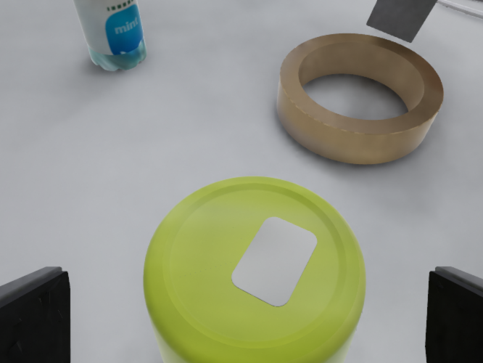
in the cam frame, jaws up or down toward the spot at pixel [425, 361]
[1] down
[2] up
[1]

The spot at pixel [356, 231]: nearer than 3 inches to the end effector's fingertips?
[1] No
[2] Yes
[1]

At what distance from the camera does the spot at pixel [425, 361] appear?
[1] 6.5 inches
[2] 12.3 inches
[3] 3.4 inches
[1]

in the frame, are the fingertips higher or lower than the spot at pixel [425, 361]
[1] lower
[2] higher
[2]

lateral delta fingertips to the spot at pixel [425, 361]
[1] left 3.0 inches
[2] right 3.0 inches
[2]

